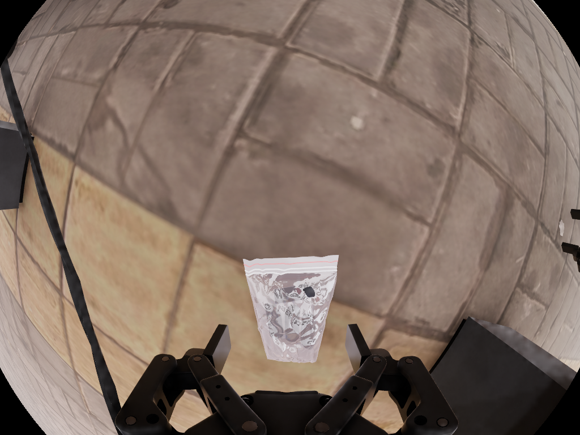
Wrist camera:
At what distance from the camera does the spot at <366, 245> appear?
187 mm.
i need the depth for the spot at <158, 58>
172 mm.
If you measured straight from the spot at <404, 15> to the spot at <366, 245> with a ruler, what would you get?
273 mm.
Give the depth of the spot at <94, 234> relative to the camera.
189 mm.
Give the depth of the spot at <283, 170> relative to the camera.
182 mm.
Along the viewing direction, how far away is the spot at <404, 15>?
164 mm.
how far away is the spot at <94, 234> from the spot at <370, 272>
298 mm.
